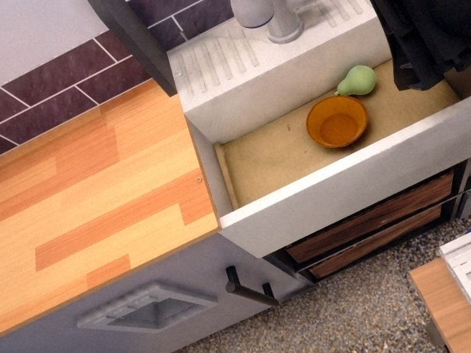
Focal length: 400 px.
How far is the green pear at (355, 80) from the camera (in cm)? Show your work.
Physical span ≈ 4.5 cm
Edges: (342, 80), (376, 80)
Span in the image = 376 - 342 = 34 px
Distance from the camera = focal length * physical span / span in the image = 400 * 4.5 / 34 = 52.9 cm
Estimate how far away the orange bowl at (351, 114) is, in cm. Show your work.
Physical span ≈ 8.1 cm
Edges: (305, 121), (367, 121)
Span in the image = 367 - 305 = 62 px
Distance from the camera = focal length * physical span / span in the image = 400 * 8.1 / 62 = 52.3 cm
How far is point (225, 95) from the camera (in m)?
0.504
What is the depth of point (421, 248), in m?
0.855
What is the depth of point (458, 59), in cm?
32.5
